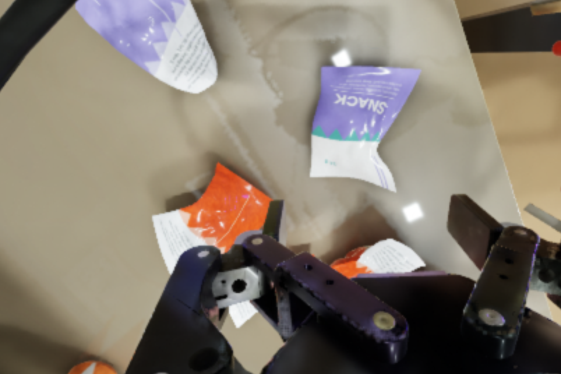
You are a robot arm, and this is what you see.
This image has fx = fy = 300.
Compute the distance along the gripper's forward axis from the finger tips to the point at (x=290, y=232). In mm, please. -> 105
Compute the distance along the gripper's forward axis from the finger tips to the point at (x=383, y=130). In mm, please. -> 84
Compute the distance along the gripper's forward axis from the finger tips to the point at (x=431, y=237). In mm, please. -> 106
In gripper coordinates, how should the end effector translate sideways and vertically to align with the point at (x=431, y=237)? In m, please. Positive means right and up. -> (0.092, -0.090)
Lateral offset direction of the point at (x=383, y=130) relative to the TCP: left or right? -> right
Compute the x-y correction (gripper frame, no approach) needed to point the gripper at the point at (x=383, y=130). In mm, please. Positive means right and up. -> (29, 24)
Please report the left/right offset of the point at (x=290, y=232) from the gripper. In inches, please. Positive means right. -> -1.9
